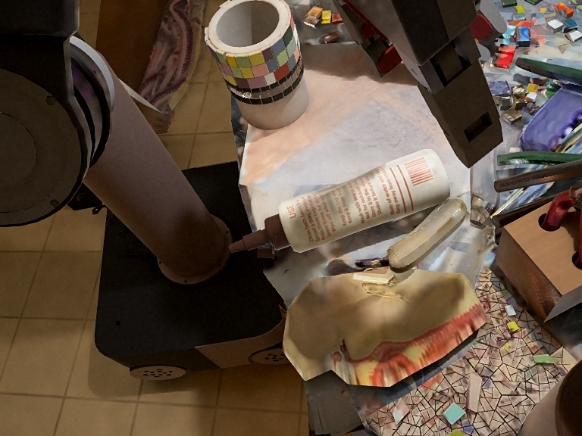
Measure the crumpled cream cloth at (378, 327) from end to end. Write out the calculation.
Actual size ~ 19.7 cm
Edges: (284, 327), (479, 327)
Size in pixels = 479 - 284 = 195 px
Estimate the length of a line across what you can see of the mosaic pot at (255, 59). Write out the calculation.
Actual size ~ 10.0 cm
Edges: (220, 72), (300, 52)
Size in pixels = sqrt((300 - 220)**2 + (72 - 52)**2) = 82 px
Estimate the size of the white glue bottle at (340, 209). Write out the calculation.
Actual size ~ 18.4 cm
Edges: (284, 230), (445, 171)
Size in pixels = sqrt((445 - 284)**2 + (230 - 171)**2) = 171 px
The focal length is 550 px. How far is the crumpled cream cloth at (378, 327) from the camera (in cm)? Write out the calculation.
Depth = focal length * actual size / size in pixels = 550 * 19.7 / 195 = 55.6 cm
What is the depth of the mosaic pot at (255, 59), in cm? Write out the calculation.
Depth = focal length * actual size / size in pixels = 550 * 10.0 / 82 = 67.1 cm
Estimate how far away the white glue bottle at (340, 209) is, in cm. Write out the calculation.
Depth = focal length * actual size / size in pixels = 550 * 18.4 / 171 = 59.2 cm
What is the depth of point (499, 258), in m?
0.576
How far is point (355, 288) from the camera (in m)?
0.585
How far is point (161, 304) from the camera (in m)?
1.296
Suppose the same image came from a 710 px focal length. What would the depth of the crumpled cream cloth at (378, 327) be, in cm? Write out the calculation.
Depth = focal length * actual size / size in pixels = 710 * 19.7 / 195 = 71.7 cm
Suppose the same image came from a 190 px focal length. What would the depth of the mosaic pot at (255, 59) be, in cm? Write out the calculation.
Depth = focal length * actual size / size in pixels = 190 * 10.0 / 82 = 23.2 cm
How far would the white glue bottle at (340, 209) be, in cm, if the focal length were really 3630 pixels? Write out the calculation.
Depth = focal length * actual size / size in pixels = 3630 * 18.4 / 171 = 390.6 cm
